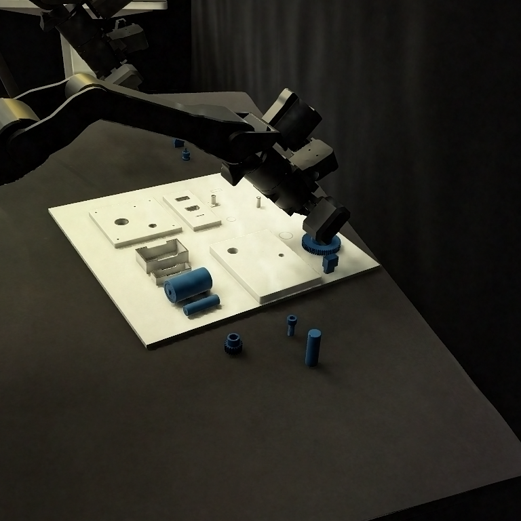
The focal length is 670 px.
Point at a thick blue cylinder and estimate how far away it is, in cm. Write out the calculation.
Location: (193, 285)
Opposite edges: (165, 293), (210, 276)
Size in pixels = sqrt((210 - 165)^2 + (293 - 276)^2) = 48 px
True size ≈ 6.5 cm
Depth = focal length * true size / size in pixels = 670 * 6.5 / 48 = 90.7 cm
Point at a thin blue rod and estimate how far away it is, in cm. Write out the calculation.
Location: (200, 306)
Opposite edges: (183, 311), (219, 298)
Size in pixels = sqrt((219 - 183)^2 + (311 - 298)^2) = 38 px
True size ≈ 5.2 cm
Depth = focal length * true size / size in pixels = 670 * 5.2 / 38 = 91.7 cm
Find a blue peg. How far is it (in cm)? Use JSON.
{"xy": [315, 335], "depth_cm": 81.5}
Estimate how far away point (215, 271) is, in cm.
98.0
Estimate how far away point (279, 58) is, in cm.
244.4
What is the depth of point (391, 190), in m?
1.761
